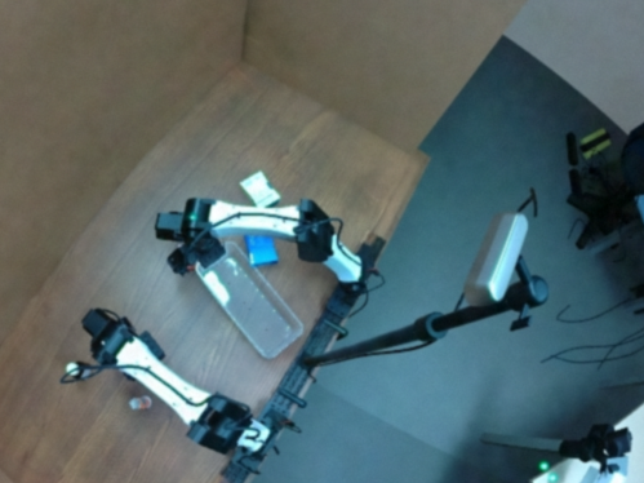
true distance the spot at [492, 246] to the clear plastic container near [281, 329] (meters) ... 0.91
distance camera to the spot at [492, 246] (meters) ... 0.31
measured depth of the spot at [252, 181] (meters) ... 1.25
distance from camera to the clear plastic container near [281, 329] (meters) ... 1.15
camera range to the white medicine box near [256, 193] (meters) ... 1.24
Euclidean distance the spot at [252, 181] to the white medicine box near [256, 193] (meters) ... 0.04
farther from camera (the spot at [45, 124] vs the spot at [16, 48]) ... spot at [45, 124]
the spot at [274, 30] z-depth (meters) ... 1.25
